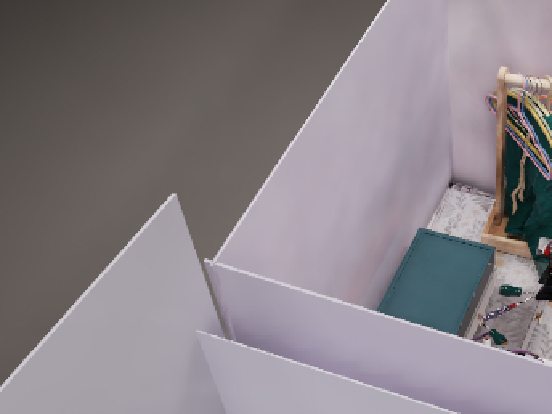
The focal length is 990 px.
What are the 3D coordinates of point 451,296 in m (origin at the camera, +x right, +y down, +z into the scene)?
(0.479, 0.242, 2.650)

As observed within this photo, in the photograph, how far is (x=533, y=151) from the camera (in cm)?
267.8

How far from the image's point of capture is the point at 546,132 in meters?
2.570

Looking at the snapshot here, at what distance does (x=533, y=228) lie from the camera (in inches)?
110.25

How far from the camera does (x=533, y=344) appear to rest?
8.824ft

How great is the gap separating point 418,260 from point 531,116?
50.9 centimetres

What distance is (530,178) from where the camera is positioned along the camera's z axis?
2774 mm

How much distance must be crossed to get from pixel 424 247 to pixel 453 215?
1.060 feet

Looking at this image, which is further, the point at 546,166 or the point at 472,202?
the point at 472,202

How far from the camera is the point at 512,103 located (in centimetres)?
275.4

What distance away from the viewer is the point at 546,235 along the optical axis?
282.6cm

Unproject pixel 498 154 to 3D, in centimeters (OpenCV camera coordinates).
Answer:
(63.8, -15.0, 279.1)

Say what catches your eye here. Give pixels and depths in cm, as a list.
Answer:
- wooden clothes rack [493, 225]: 297.6 cm

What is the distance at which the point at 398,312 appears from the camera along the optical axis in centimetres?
264.3

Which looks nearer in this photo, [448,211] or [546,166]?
[546,166]

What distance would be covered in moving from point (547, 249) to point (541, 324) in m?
0.451

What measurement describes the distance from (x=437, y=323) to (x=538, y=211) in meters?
0.474
